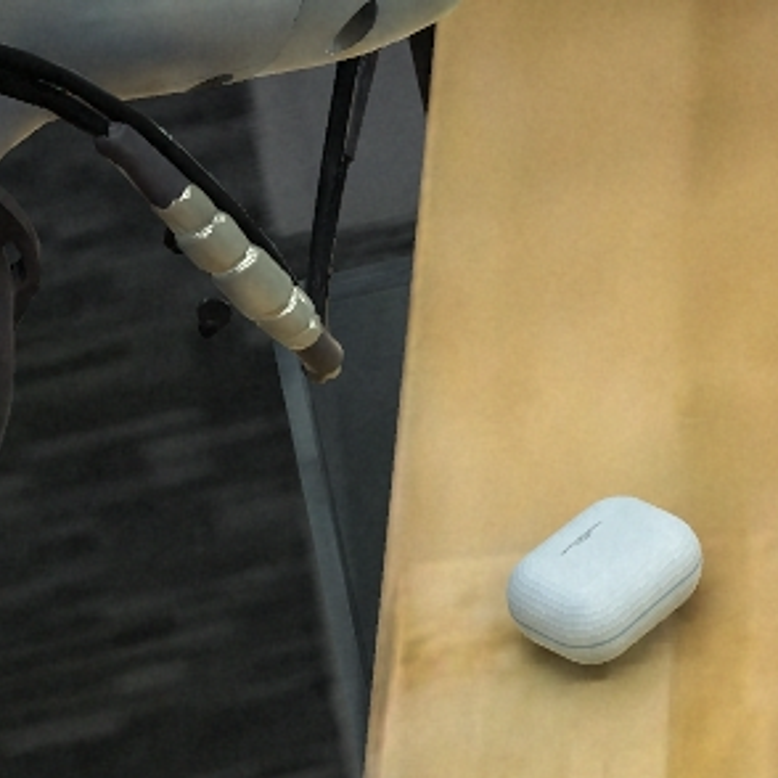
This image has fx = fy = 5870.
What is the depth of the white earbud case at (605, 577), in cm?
195.7
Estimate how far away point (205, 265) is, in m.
1.25
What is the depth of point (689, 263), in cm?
209.2
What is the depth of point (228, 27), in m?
1.26
